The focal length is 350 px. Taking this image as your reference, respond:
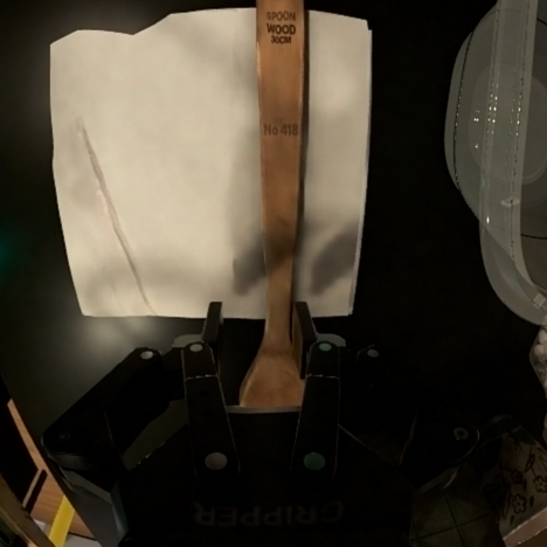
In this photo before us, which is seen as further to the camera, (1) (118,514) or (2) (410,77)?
(2) (410,77)

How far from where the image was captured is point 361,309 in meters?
0.21

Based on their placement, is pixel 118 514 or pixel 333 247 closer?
pixel 118 514

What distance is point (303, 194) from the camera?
172 millimetres

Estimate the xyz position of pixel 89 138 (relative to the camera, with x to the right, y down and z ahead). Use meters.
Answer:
(-0.094, -0.070, 0.152)

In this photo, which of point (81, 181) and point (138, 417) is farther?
point (81, 181)

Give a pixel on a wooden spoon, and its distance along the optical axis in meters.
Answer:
(276, 389), 0.216 meters

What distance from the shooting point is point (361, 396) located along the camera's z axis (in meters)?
0.13

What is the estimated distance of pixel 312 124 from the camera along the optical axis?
15.8 cm

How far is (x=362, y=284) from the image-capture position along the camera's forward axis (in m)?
0.20

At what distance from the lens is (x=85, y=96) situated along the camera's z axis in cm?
14.3

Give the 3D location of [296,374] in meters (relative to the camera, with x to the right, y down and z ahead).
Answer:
(0.015, 0.063, 0.209)

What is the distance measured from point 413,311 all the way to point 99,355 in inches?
8.24

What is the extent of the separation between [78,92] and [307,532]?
7.72 inches

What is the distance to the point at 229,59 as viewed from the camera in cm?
14.2

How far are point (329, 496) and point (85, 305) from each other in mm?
179

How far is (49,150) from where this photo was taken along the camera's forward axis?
15.4 centimetres

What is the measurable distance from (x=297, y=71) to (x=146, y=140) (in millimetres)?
80
